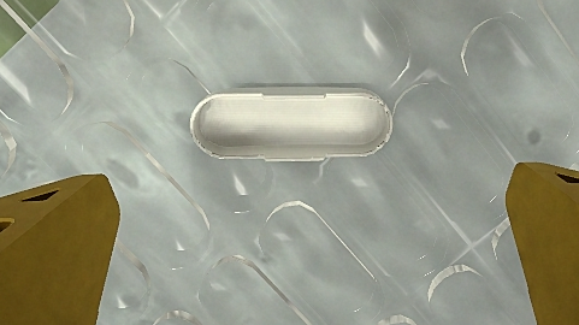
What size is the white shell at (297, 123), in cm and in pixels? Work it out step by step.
Real size ≈ 7.0 cm
Opposite edges: (190, 123), (392, 123)
Apparent size = 392 - 190 = 202 px
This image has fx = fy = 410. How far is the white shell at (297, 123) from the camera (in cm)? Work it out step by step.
Distance from the camera = focal length × real size / apparent size = 410 × 7.0 / 202 = 14.2 cm
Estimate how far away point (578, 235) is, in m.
0.07
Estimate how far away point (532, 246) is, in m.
0.09
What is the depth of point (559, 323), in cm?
8.0
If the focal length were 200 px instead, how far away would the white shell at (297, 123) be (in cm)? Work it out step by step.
Distance from the camera = focal length × real size / apparent size = 200 × 7.0 / 202 = 6.9 cm
